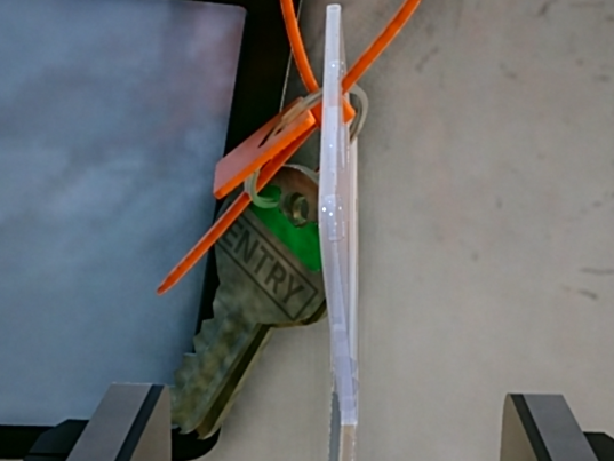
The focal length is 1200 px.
Are the camera and the surface at (613, 397) separated by more than 10 cm? Write 1 for yes and 0 for no. Answer: 1
What's the range from the camera to the orange loop keychain at (308, 277)? Report lengths in cm. Just the number. Answer: 17.8
Estimate the camera's range to the surface at (205, 271). Report lengths in cm. Just the number. Answer: 20.4
How far apart are the surface at (205, 271) and the orange loop keychain at (308, 277) in real space, point to point? Report lengths in cm. Just the number. Answer: 3.1
distance camera the surface at (112, 357)
Report lengths in cm. Just the number. Answer: 21.3
Say the depth of the surface at (609, 28). Report lengths in cm. Just the number. Answer: 17.9
How long would a straight line from the surface at (609, 28) to the surface at (432, 151) be? Report lengths in cm. Just the number. Answer: 3.4
How far does the surface at (557, 111) lie from the point of view of this shot? Report lengths in cm. Just the number. Answer: 18.8
